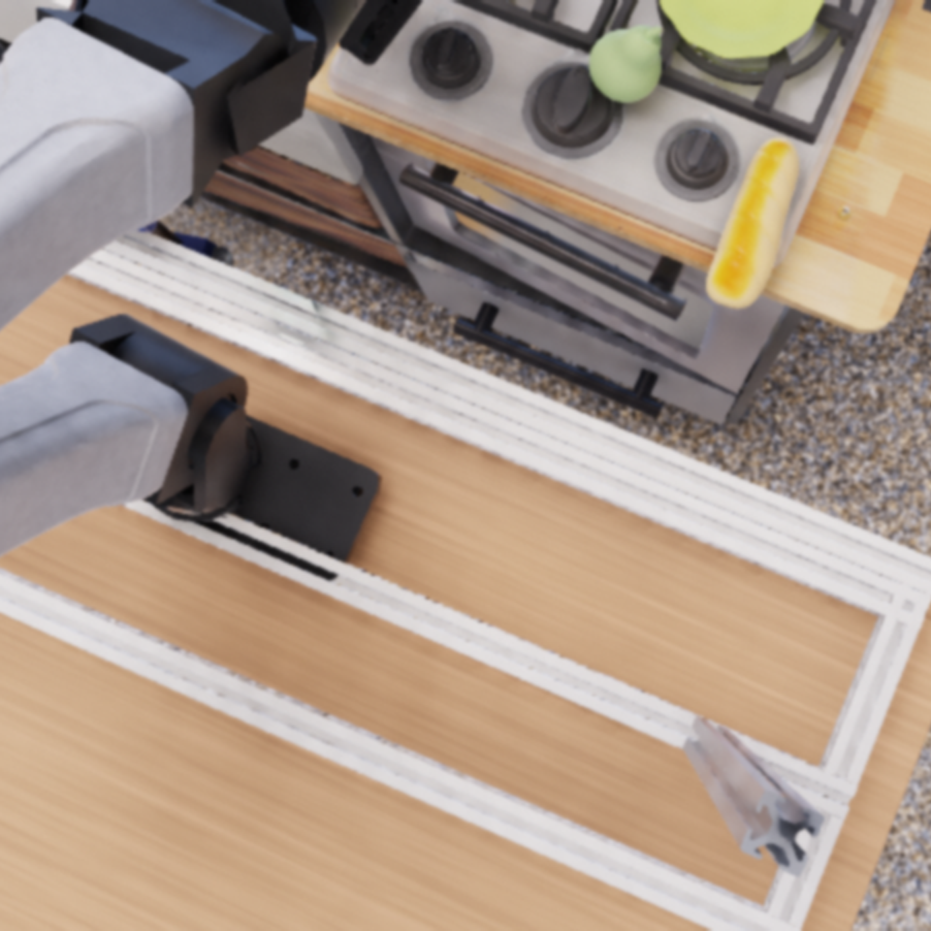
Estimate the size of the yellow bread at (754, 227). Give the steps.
Actual size ≈ 10.0 cm
Endpoints: (727, 306), (786, 139)
Size in pixels = sqrt((786 - 727)^2 + (306 - 139)^2) = 177 px
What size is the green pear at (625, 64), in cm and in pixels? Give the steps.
Actual size ≈ 4.1 cm
Endpoints: (625, 29), (625, 102)
Size in pixels = 102 - 29 = 73 px
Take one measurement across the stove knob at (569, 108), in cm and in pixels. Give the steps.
Actual size ≈ 4.6 cm
Endpoints: (547, 78), (595, 141)
Size in pixels = sqrt((595 - 547)^2 + (141 - 78)^2) = 79 px
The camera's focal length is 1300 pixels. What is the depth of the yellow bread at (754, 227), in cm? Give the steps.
Depth = focal length * actual size / size in pixels = 1300 * 10.0 / 177 = 73.4 cm
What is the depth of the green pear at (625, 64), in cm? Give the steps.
Depth = focal length * actual size / size in pixels = 1300 * 4.1 / 73 = 73.0 cm
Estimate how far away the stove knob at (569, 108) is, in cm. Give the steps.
Depth = focal length * actual size / size in pixels = 1300 * 4.6 / 79 = 75.7 cm
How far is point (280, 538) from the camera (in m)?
0.732
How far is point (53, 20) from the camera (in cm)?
46.1
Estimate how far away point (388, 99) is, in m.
0.770
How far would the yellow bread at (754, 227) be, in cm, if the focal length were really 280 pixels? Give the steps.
Depth = focal length * actual size / size in pixels = 280 * 10.0 / 177 = 15.8 cm
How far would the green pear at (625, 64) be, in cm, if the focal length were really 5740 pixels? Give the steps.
Depth = focal length * actual size / size in pixels = 5740 * 4.1 / 73 = 322.4 cm
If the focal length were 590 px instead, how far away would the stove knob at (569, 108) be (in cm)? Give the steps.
Depth = focal length * actual size / size in pixels = 590 * 4.6 / 79 = 34.4 cm
